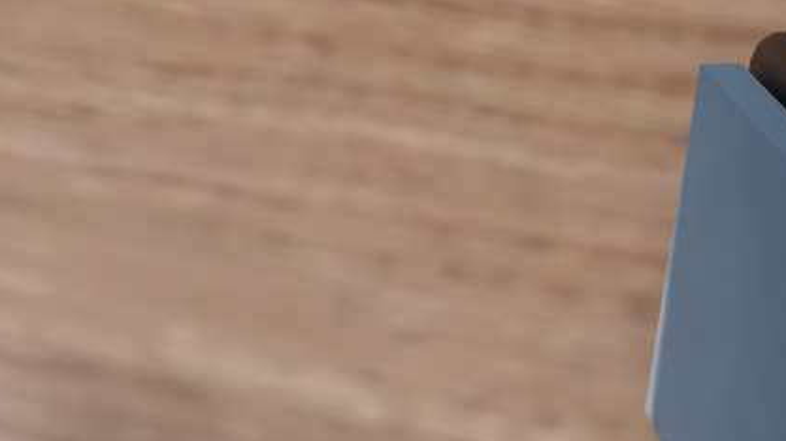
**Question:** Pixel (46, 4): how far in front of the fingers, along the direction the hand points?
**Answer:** Approx. 65 millimeters.

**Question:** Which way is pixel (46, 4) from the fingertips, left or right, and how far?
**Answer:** Looks like 16 millimeters left.

